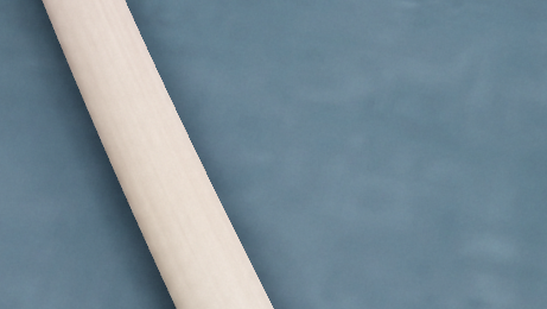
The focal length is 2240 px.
does the camera sit more than 20 inches from the spot at (184, 265)
=> No
What is the distance between the camera and the spot at (183, 287)?
=> 14.8 inches
Depth estimate for the spot at (151, 90), please.
=> 16.1 inches
What's the distance from my viewpoint to the spot at (173, 259)?
=> 15.0 inches
